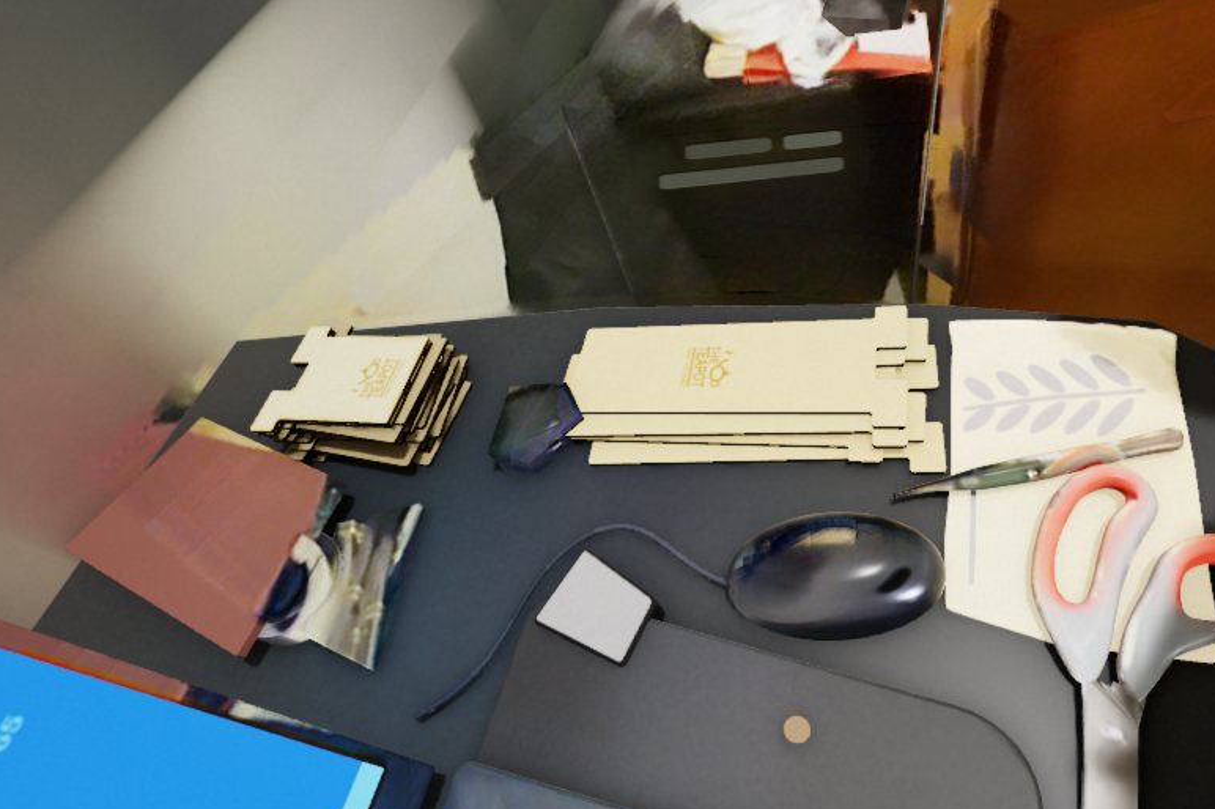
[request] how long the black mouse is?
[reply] around 10.8 centimeters
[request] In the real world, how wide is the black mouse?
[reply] around 6.4 centimeters
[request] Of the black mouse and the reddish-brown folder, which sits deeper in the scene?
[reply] the reddish-brown folder
